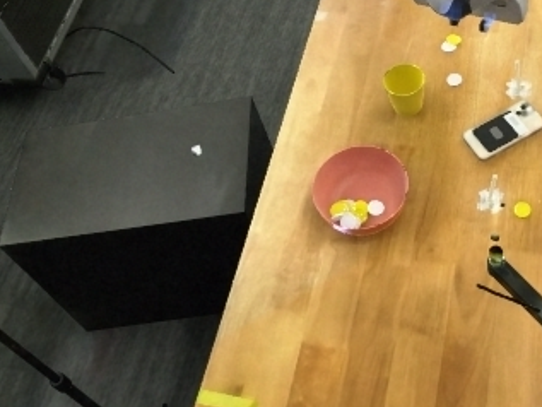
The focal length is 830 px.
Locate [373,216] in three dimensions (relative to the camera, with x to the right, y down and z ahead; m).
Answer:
(0.184, 0.022, 1.493)

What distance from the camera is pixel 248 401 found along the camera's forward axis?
54.62 inches

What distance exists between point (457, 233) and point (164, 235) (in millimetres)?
754

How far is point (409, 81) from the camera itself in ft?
5.18

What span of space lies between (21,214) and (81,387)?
1.813ft

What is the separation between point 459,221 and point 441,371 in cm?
26.6

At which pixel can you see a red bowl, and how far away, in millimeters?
(375, 176), 1528 millimeters

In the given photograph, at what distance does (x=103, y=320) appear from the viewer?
7.651 feet

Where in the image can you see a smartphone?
(530,123)

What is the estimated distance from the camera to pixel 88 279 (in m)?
2.13

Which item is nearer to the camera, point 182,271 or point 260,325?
point 260,325

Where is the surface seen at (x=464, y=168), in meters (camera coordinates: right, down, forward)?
(0.352, -0.063, 1.501)

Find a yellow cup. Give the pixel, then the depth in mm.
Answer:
(406,100), 1525 mm

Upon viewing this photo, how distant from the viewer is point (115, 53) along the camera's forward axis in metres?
2.91

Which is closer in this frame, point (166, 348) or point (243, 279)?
point (243, 279)

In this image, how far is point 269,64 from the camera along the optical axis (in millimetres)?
2730

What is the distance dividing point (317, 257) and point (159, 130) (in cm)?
70.8

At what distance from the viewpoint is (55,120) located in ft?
9.24

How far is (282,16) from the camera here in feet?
9.27

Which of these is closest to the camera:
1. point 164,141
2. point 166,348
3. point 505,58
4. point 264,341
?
point 264,341
